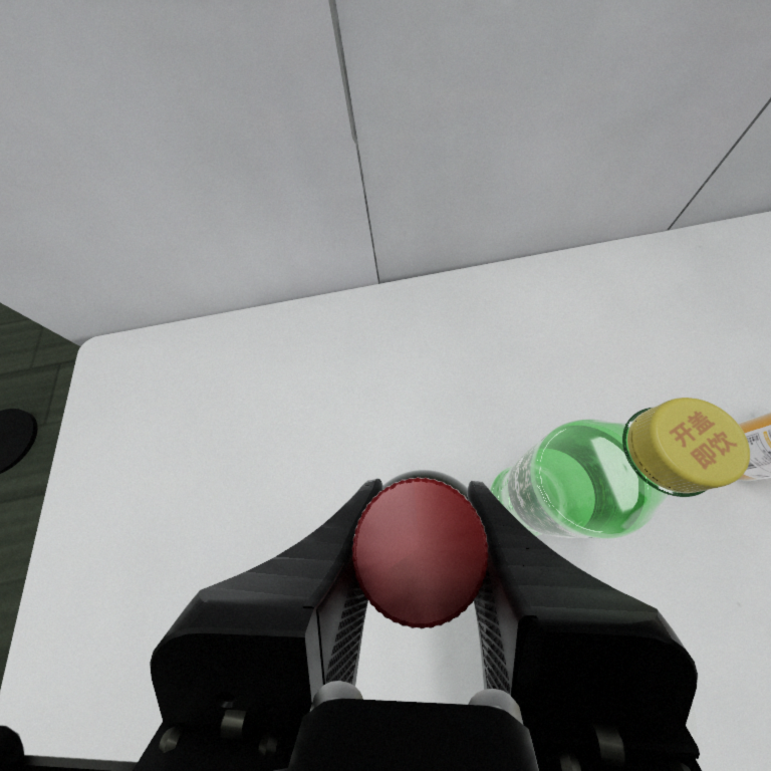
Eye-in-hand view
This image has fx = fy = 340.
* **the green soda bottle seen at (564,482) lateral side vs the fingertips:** Right
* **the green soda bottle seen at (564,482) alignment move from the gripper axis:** Right: 6.7 cm and down: 1.5 cm
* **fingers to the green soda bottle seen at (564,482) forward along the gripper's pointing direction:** 4.3 cm
